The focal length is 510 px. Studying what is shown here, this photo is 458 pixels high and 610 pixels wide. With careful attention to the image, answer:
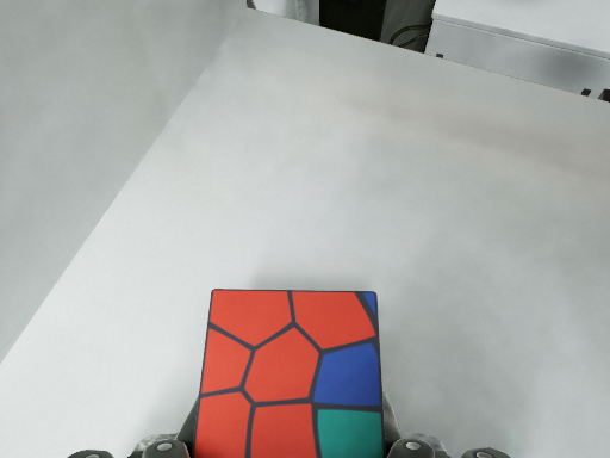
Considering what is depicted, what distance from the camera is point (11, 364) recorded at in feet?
0.727

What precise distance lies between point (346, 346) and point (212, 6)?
8.70 inches

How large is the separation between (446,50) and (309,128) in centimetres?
36.1

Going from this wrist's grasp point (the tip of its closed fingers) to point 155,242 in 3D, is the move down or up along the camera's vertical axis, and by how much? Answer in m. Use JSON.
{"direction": "up", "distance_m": 0.063}

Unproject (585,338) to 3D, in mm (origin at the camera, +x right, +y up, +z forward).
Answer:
(125, -49, 227)

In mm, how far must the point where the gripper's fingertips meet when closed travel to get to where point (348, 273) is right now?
74

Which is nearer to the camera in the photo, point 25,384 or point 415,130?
point 25,384

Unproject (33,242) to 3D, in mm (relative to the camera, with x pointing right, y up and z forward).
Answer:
(-115, -6, 216)

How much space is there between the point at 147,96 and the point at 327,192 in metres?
0.105

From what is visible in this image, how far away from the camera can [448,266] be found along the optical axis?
0.244m

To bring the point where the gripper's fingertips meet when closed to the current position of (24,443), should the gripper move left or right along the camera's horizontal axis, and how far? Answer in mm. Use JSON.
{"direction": "left", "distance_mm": 109}

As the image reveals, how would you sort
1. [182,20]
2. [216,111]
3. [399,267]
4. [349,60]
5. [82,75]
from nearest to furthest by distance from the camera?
[82,75]
[399,267]
[182,20]
[216,111]
[349,60]

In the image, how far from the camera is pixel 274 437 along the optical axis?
0.494ft

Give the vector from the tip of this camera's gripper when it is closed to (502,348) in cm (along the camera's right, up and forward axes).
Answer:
(9.2, 1.7, 3.1)

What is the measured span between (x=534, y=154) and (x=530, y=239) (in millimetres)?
54

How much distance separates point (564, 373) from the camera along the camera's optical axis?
0.718 ft

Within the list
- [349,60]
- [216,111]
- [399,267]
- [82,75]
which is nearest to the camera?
[82,75]

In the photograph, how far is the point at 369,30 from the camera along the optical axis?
1029mm

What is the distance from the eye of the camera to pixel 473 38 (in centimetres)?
55.3

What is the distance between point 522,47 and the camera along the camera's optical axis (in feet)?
1.777

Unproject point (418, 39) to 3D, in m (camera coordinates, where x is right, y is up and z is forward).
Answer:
(0.249, 0.414, 1.113)

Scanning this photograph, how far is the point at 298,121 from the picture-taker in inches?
11.40

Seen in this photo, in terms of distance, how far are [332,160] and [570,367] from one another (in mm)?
150

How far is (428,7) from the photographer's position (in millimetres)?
1166

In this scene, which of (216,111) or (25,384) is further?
(216,111)

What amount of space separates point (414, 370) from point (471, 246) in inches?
2.74

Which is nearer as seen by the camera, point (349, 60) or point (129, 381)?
point (129, 381)
